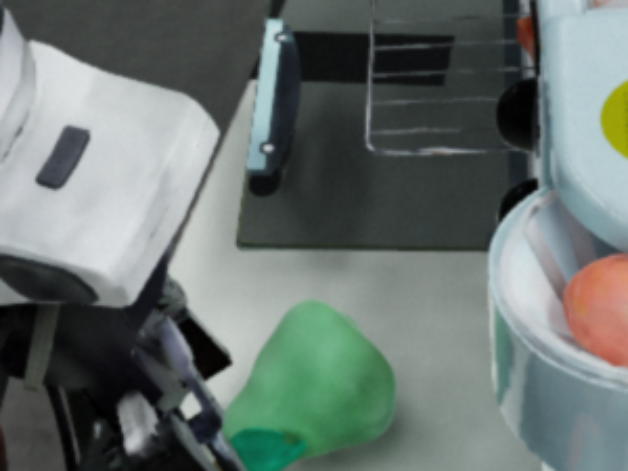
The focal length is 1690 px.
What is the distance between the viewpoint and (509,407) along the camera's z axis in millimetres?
576

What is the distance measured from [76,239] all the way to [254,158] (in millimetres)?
390

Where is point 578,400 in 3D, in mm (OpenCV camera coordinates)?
(82, 52, 535)

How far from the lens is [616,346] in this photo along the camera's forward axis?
1.820 ft

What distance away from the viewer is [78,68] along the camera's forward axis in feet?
1.640

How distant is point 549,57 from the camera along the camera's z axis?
0.631 meters

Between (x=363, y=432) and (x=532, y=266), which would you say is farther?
(x=363, y=432)

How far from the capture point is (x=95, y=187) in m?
0.474

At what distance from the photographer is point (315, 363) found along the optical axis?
73.0 centimetres

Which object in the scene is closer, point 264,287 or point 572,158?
point 572,158

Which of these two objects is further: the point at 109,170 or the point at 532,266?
the point at 532,266

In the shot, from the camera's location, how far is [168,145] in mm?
479

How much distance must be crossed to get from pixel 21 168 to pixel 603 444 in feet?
0.670

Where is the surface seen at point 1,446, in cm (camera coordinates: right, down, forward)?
(-19.8, 13.4, 106.1)

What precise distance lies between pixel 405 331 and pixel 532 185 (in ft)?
0.405

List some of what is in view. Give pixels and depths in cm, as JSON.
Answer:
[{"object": "green toy fruit", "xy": [319, 361], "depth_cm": 73.0}]

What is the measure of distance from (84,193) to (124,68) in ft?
6.238

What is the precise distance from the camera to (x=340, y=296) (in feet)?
2.769
